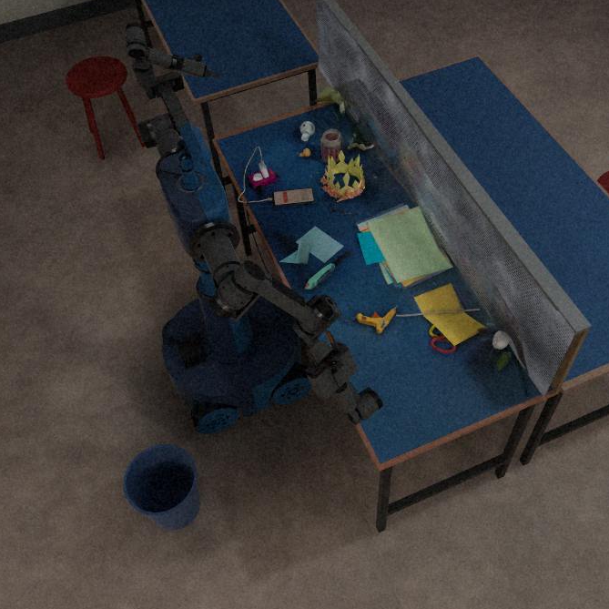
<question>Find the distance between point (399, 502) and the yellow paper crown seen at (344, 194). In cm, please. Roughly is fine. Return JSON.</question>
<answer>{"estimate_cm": 118}</answer>
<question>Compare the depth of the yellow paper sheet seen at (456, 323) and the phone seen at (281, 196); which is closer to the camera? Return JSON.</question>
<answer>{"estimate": "yellow paper sheet"}</answer>
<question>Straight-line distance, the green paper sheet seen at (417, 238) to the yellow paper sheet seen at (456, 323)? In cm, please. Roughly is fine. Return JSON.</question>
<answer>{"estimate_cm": 39}</answer>
